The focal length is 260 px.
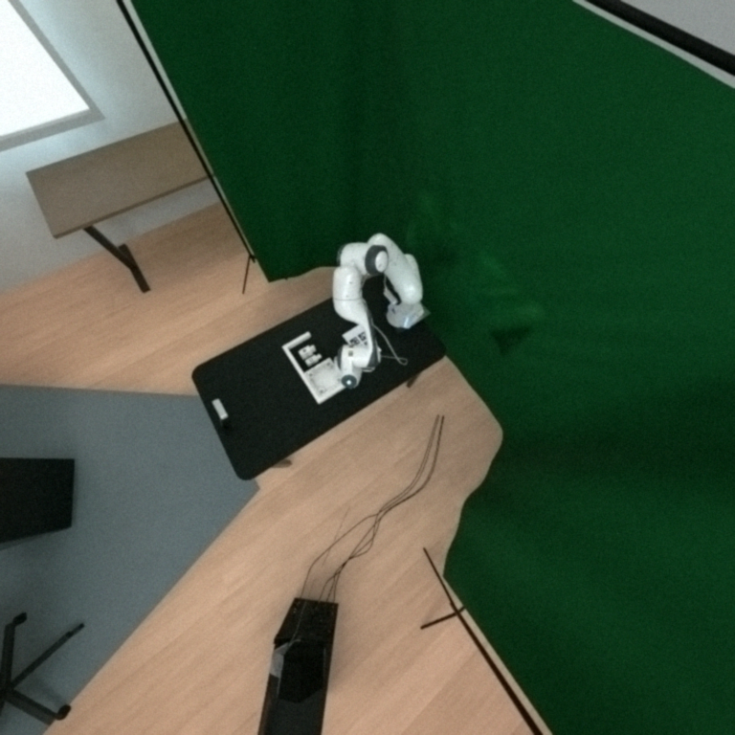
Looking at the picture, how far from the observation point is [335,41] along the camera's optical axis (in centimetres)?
121.6

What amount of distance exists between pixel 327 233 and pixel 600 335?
2007 mm

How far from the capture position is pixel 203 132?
1391mm

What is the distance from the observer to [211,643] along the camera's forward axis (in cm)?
159.5

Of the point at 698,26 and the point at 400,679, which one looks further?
the point at 400,679

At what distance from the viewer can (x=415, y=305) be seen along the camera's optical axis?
1471 millimetres

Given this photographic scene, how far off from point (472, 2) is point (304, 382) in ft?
5.189

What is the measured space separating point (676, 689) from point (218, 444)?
2.313m

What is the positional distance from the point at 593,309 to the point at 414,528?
1.692 metres

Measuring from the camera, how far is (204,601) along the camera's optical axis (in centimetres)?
166.4

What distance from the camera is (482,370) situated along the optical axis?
194.2 centimetres

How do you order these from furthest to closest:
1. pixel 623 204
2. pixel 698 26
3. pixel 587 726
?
pixel 698 26
pixel 623 204
pixel 587 726

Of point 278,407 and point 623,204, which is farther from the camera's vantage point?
point 278,407

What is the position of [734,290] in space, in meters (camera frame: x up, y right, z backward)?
(0.218, 1.037, -0.734)

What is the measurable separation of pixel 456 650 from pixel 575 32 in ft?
9.350

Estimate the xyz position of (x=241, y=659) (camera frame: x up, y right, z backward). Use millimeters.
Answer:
(-1770, -762, -1573)

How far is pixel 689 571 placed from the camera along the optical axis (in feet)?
2.147

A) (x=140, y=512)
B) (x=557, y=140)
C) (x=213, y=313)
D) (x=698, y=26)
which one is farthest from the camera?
(x=213, y=313)

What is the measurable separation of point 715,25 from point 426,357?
64.72 inches

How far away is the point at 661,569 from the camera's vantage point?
706 millimetres

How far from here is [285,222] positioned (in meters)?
2.027

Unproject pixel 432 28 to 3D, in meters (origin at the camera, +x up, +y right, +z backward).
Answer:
(1.332, 0.254, -1.020)
